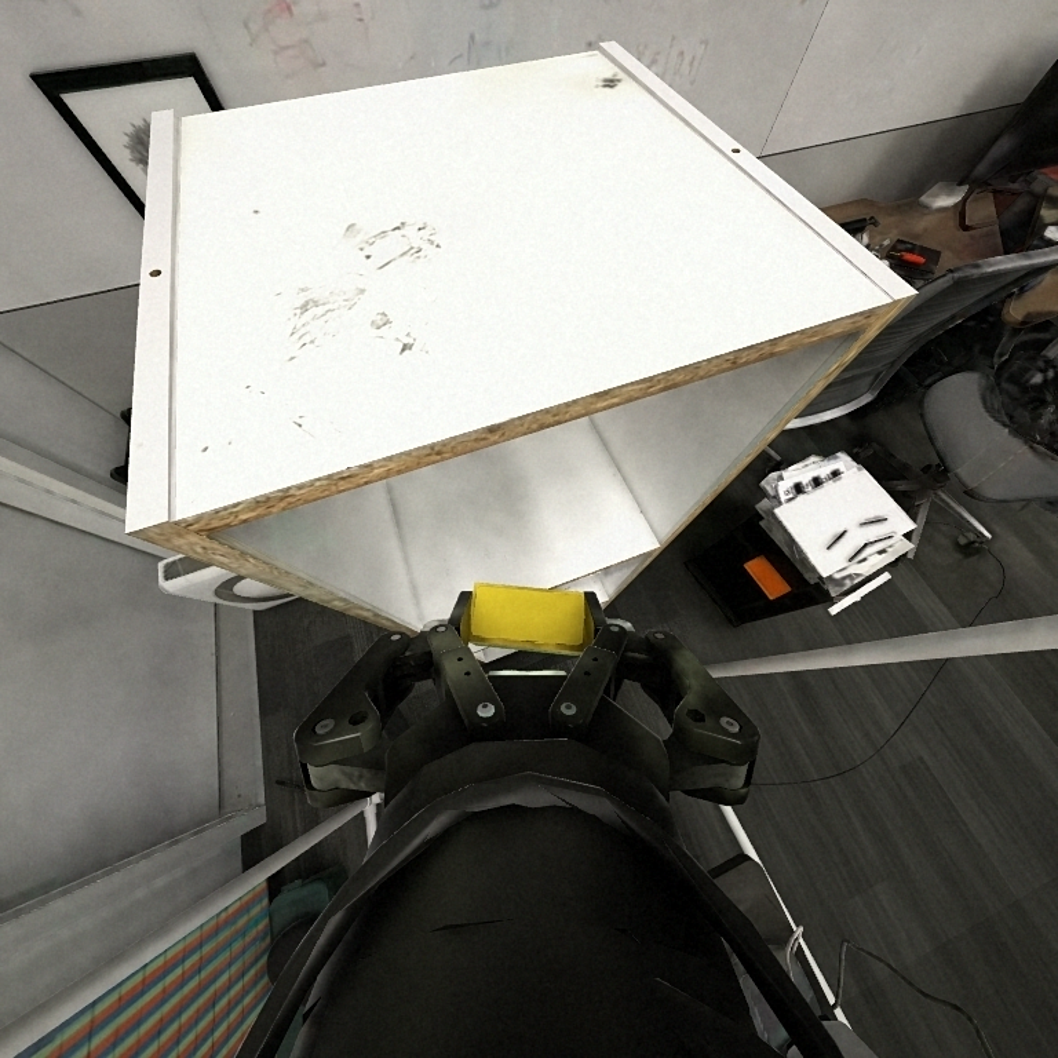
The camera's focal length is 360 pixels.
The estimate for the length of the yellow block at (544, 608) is 6.0 cm.
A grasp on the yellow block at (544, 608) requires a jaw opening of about 3.3 cm.
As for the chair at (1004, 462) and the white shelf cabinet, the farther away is the chair.
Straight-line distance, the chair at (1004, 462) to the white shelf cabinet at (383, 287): 195.2 cm.
